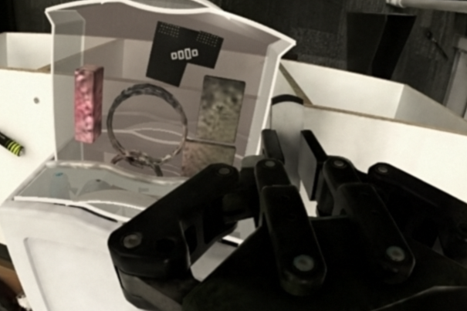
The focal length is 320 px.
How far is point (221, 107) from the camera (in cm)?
24.3
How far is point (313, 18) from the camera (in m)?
1.064
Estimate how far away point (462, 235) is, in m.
0.078
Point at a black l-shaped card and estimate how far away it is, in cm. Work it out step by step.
Pixel: (172, 59)
Opposite edges: (151, 50), (215, 64)
Size in pixels = sqrt((215 - 151)**2 + (64 - 50)**2) = 66 px
Physical size ~ 4.6 cm
Distance = focal length * physical size / size in pixels = 320 * 4.6 / 66 = 22.3 cm
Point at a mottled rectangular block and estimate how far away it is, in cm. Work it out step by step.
Pixel: (203, 151)
Opposite edges: (107, 117), (235, 152)
Size in pixels = sqrt((235 - 107)**2 + (152 - 117)**2) = 133 px
Physical size ~ 10.9 cm
Distance = focal length * physical size / size in pixels = 320 * 10.9 / 133 = 26.2 cm
